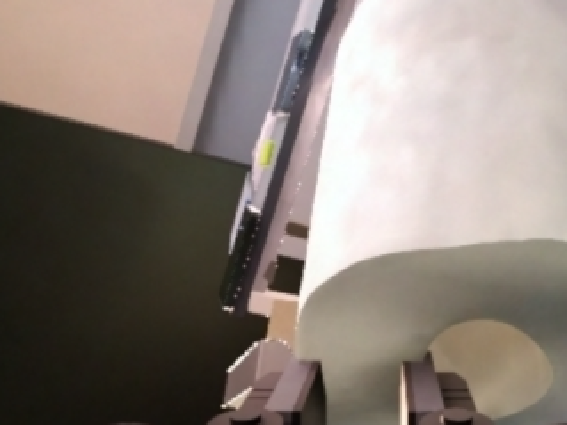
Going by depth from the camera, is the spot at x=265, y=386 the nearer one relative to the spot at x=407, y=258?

no

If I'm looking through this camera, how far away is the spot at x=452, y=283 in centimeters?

about 11 cm

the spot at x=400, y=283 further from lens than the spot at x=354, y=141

no

